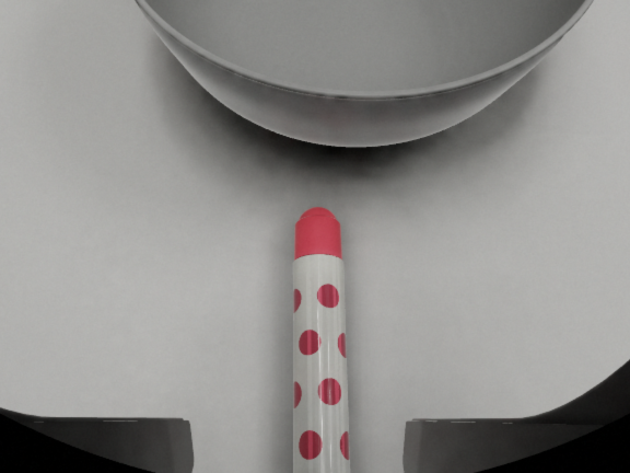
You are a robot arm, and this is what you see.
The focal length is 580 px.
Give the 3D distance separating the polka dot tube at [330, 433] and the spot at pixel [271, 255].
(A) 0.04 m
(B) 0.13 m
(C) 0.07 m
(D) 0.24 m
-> (C)
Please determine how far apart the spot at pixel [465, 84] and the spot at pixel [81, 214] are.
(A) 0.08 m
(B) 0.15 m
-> (B)
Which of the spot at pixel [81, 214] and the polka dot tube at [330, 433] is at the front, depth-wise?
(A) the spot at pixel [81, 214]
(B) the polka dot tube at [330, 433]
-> (B)
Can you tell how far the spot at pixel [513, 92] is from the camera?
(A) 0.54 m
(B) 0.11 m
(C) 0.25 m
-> (C)
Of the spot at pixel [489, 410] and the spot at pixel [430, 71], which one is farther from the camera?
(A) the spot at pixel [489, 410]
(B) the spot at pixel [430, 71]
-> (B)
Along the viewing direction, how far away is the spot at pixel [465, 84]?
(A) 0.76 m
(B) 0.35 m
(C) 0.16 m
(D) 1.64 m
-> (C)
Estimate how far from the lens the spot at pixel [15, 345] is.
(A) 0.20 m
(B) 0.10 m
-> (A)
